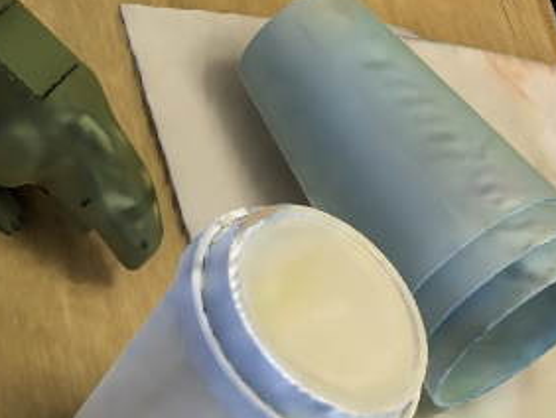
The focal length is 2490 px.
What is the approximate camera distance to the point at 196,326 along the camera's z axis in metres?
0.76

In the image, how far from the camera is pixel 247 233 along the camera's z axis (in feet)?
2.55

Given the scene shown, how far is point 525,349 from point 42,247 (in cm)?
21.1

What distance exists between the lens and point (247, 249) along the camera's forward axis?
776 millimetres

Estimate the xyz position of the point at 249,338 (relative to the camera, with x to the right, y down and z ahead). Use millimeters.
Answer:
(-9, 39, 754)

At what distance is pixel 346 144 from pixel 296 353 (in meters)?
0.20

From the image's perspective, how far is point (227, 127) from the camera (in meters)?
0.99

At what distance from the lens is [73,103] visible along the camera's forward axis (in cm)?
86.7

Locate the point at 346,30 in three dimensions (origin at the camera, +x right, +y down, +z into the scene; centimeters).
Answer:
(2.7, -7.0, 97.1)

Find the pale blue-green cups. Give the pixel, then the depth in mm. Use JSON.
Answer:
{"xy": [438, 162], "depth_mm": 937}

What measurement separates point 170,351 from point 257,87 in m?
0.23

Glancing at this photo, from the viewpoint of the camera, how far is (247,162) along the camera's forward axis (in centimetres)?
98.8

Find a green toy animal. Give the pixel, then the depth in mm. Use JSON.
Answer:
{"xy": [2, 91], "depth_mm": 866}

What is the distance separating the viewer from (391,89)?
95.6 cm

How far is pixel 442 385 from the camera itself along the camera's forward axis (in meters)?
0.97
